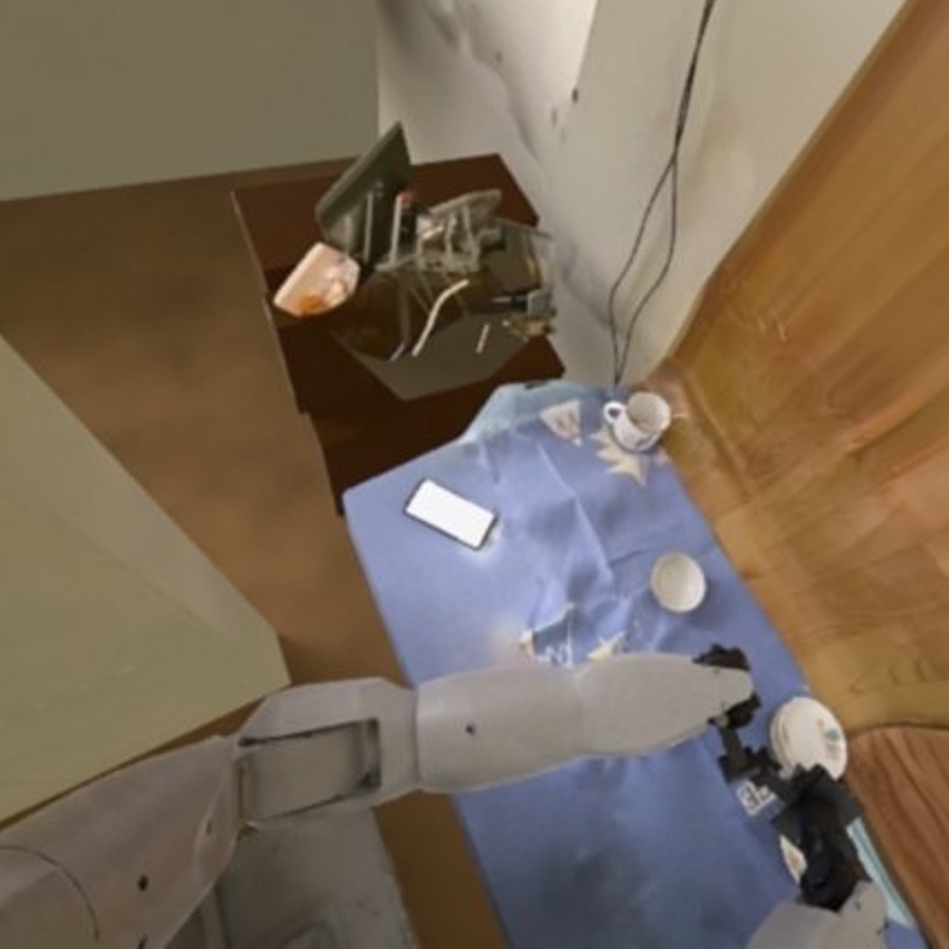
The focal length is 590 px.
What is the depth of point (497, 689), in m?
0.58
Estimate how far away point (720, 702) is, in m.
0.59
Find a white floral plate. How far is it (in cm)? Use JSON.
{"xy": [820, 734], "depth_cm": 91.1}
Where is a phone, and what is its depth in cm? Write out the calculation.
Location: (439, 513)
Opposite edges: (411, 494), (489, 533)
Size in pixels = sqrt((489 - 411)**2 + (533 - 494)**2) = 87 px
True size ~ 14.1 cm
Distance from the camera = focal length * true size / size in pixels = 590 * 14.1 / 87 = 95.6 cm
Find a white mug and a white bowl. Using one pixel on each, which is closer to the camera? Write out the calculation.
White mug: pixel (658, 408), depth ~ 109.6 cm
White bowl: pixel (680, 575), depth ~ 98.1 cm
Depths: 98.1 < 109.6
Answer: white bowl
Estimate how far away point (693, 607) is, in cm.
93.6
